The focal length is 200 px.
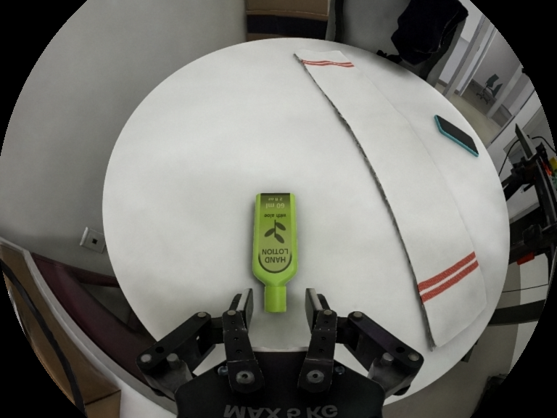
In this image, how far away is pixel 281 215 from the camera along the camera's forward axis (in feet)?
0.625

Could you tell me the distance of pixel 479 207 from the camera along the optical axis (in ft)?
0.739

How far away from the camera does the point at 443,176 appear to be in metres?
0.248

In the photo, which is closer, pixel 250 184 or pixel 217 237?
pixel 217 237

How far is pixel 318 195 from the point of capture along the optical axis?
0.224 meters

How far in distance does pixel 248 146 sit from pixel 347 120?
161 mm

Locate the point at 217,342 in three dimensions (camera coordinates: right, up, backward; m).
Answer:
(-0.038, -0.083, -0.098)

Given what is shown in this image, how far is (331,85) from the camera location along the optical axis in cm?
33.1

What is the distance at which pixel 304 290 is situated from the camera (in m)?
0.179

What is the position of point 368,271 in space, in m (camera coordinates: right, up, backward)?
(0.096, -0.067, -0.187)

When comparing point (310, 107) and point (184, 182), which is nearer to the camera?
point (184, 182)

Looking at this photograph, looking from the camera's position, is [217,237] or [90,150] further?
[90,150]

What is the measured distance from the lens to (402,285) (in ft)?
0.586

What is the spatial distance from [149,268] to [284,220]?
6.40 inches

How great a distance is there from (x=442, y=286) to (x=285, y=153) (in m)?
0.271

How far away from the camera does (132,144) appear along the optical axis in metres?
0.264

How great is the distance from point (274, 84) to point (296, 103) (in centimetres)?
7.9
